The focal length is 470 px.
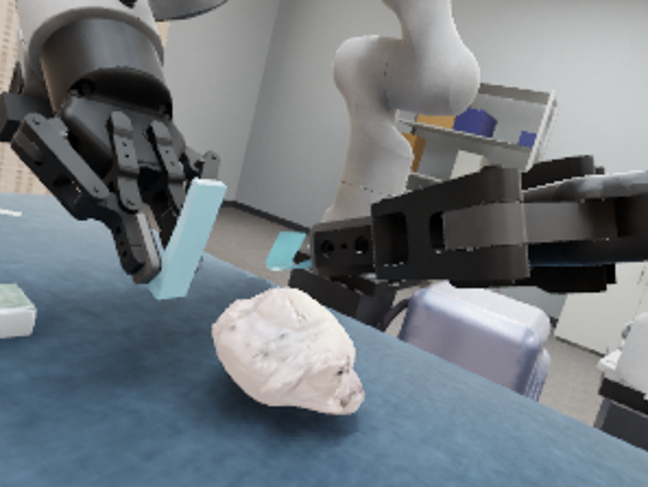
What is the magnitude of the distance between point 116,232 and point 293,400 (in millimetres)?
159

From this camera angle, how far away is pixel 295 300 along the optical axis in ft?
1.122

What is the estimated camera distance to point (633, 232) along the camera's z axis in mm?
105

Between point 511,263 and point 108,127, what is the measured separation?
276 millimetres

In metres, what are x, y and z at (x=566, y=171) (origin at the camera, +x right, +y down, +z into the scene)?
(0.070, -0.021, 0.130)

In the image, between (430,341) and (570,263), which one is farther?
(430,341)

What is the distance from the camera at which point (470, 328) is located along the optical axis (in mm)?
688

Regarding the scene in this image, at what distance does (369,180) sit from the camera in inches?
29.15

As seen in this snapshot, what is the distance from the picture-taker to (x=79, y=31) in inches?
12.12

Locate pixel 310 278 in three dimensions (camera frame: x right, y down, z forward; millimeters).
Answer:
(-17, 59, 785)

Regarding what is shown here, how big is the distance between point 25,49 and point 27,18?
2.2cm

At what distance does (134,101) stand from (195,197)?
0.372 ft

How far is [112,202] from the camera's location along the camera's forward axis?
0.921 feet

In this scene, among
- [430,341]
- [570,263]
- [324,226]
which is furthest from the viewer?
[430,341]

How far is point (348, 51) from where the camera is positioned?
762 millimetres

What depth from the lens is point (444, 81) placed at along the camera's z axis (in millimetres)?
670

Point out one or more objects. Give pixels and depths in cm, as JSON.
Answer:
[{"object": "pale pink lumpy mass", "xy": [302, 365], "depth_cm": 31.7}]
